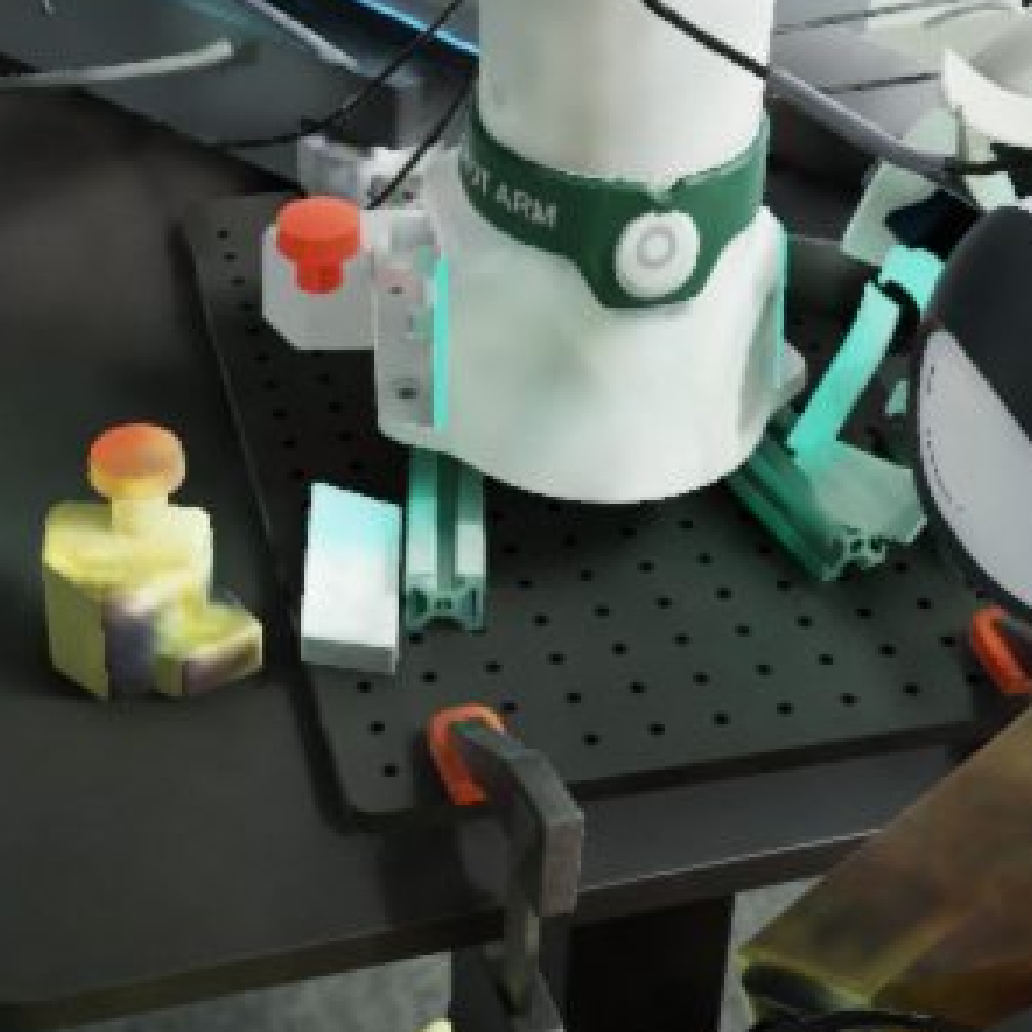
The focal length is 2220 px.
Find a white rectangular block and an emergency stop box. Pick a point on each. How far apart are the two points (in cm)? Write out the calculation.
White rectangular block: at (355, 526), depth ≈ 93.4 cm
Emergency stop box: at (134, 617), depth ≈ 86.3 cm
Offset in the image plane ≈ 9.0 cm
Depth offset = 93.4 − 86.3 = 7.1 cm
Total distance = √(offset in the image plane² + depth offset²) = √(9.0² + 7.1²) = 11.5 cm
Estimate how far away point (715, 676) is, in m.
0.880
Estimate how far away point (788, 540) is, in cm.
94.5
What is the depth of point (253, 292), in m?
1.113
